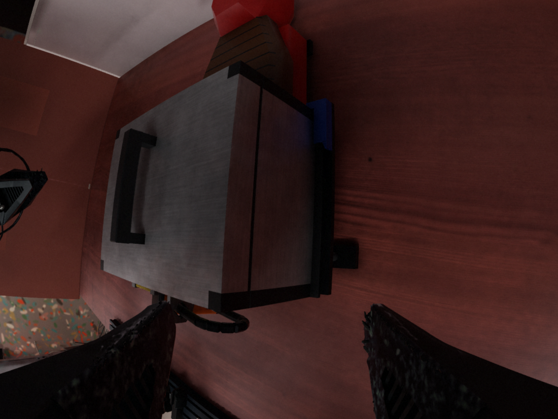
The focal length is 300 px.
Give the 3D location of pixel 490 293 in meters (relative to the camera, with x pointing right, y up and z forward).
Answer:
(0.192, -0.078, 0.219)

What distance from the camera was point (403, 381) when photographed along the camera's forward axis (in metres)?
0.062

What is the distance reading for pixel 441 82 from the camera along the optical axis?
268 mm

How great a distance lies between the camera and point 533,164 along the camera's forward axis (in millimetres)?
205

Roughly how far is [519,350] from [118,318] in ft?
2.557

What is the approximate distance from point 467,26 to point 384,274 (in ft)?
0.963

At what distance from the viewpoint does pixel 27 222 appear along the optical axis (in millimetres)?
718

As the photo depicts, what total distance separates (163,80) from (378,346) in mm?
745

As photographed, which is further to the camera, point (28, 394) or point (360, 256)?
point (360, 256)

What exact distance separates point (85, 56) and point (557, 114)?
1.125 m

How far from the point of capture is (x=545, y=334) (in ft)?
0.579

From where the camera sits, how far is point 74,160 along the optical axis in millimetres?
831

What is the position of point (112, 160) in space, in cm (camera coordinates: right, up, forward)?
(-20.0, 5.8, 31.9)

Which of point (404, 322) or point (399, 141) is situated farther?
point (399, 141)

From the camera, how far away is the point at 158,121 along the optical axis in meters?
0.255

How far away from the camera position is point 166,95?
624 mm

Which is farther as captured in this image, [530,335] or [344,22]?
[344,22]
